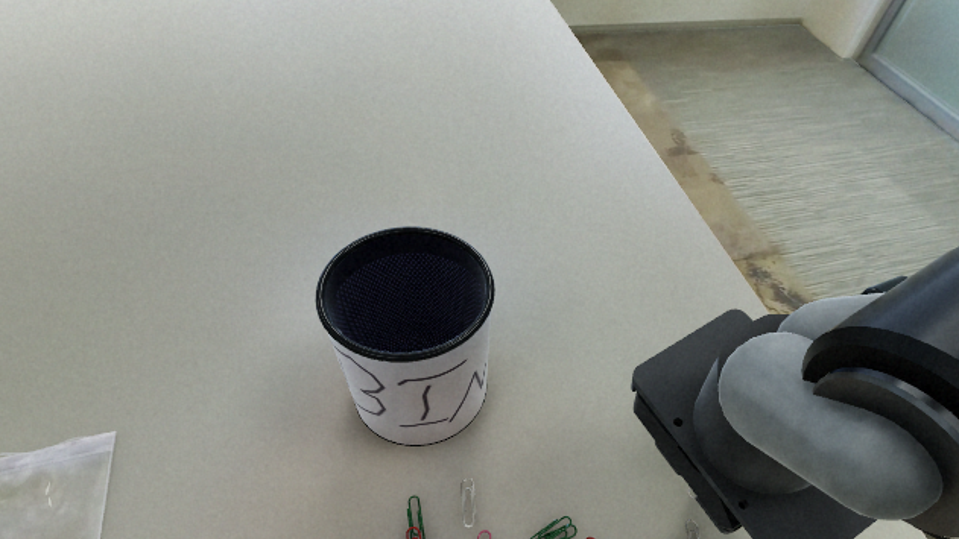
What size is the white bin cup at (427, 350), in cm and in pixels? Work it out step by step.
Actual size ~ 12.3 cm
Endpoints: (378, 230), (461, 431)
Size in pixels = sqrt((461 - 378)**2 + (431 - 230)**2) = 217 px
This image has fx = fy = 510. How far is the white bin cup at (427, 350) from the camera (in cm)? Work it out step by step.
Depth = focal length * actual size / size in pixels = 510 * 12.3 / 217 = 28.9 cm
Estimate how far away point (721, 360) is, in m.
0.184
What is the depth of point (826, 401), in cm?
12.1
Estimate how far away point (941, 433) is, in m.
0.097
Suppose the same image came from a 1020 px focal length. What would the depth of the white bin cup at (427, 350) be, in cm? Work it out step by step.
Depth = focal length * actual size / size in pixels = 1020 * 12.3 / 217 = 57.8 cm
